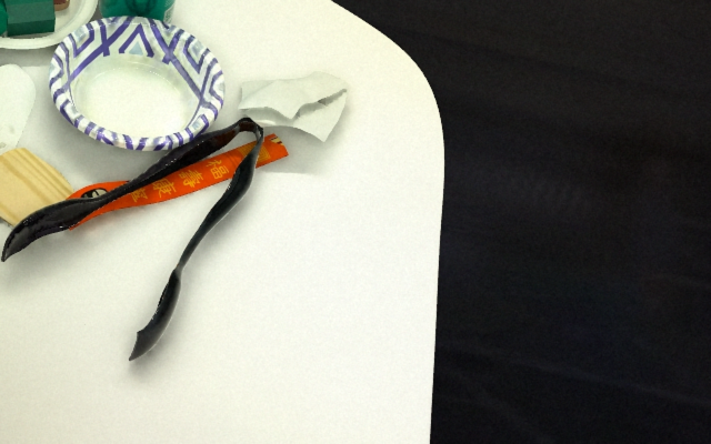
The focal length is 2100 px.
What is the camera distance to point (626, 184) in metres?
2.91

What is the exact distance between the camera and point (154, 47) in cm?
183.3

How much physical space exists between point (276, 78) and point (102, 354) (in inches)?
13.56

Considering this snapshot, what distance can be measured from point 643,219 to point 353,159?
111.9 centimetres

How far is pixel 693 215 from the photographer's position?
2896mm

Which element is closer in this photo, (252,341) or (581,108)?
(252,341)

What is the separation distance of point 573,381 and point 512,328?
0.347 feet

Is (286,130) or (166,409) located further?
(286,130)

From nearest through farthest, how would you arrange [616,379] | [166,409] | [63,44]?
1. [166,409]
2. [63,44]
3. [616,379]

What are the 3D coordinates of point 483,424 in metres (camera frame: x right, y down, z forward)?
(0.159, 0.252, 2.607)

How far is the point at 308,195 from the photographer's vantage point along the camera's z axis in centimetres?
179.2

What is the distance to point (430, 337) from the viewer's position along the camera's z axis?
5.658 ft

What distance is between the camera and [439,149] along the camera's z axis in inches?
73.07

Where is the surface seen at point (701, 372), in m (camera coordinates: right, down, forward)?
(0.449, 0.196, 2.728)

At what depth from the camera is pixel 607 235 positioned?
284.1 cm

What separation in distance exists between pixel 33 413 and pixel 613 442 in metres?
1.18

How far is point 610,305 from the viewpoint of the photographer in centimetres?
276.6
